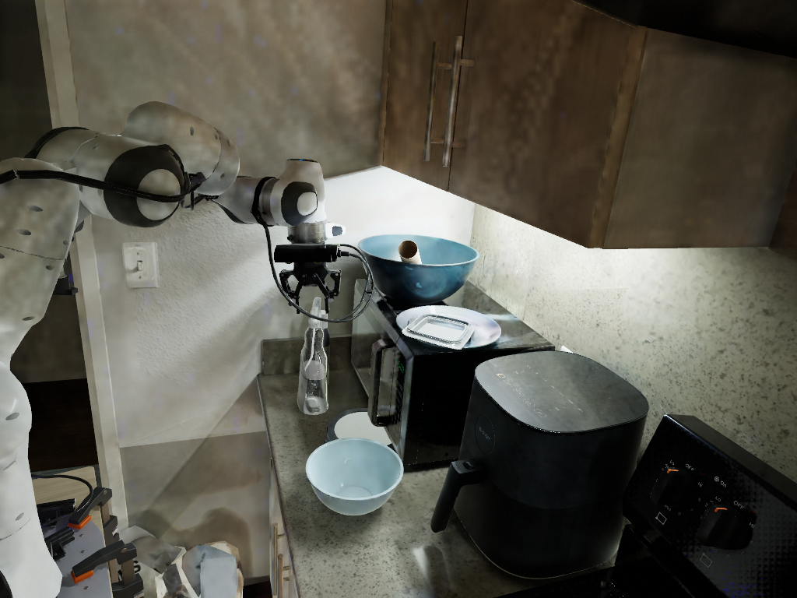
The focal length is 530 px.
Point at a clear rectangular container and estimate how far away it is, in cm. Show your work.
Location: (416, 329)
Edge pixels: (407, 322), (472, 338)
Span in the image = √((472 - 407)² + (338 - 322)²) = 67 px
Physical span ≈ 13.8 cm
Distance = focal length · physical span / span in the image = 530 · 13.8 / 67 = 109.2 cm
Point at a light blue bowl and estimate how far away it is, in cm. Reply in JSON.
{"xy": [363, 463], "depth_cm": 108.4}
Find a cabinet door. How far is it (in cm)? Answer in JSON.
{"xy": [559, 58], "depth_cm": 65.5}
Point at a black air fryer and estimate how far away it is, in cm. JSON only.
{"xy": [523, 422], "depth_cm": 80.4}
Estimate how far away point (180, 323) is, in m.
1.364
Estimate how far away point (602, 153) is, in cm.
59.1
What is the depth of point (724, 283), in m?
0.781
